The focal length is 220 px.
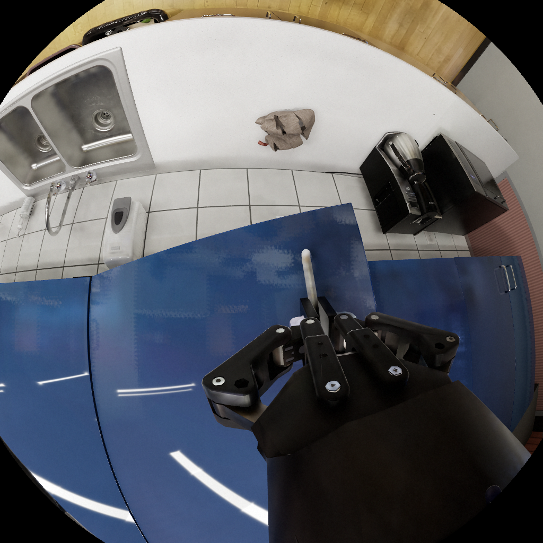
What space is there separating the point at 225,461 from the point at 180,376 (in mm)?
109

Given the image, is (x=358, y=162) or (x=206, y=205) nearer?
(x=206, y=205)

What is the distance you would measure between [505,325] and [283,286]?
0.908 meters

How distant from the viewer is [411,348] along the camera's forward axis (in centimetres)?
10.7

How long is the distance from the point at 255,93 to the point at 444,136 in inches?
31.43

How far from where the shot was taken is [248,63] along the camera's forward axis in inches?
16.52

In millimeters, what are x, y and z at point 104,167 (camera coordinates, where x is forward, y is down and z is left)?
(665, -438, 704)

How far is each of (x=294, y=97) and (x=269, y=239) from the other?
0.632 metres

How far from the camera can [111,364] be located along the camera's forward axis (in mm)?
247

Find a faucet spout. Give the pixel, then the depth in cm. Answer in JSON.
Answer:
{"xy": [50, 193], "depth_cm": 43.0}

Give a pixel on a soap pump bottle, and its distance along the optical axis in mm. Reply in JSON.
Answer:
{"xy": [31, 207], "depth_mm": 606}

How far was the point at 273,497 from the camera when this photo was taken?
3.6 cm

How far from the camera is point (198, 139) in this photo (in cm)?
68.1

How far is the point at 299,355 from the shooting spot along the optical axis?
11.9 centimetres

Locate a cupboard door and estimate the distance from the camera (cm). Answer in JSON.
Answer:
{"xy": [479, 273], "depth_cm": 48.5}

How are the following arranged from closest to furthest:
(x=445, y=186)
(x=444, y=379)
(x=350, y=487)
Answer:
(x=350, y=487), (x=444, y=379), (x=445, y=186)

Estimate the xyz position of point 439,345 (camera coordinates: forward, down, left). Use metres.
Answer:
(0.081, 0.036, -0.082)

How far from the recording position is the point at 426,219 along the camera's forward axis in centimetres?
69.4

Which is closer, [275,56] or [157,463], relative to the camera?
[157,463]

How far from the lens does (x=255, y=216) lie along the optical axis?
0.810 m

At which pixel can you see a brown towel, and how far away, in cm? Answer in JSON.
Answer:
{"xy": [279, 140], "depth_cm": 67.9}
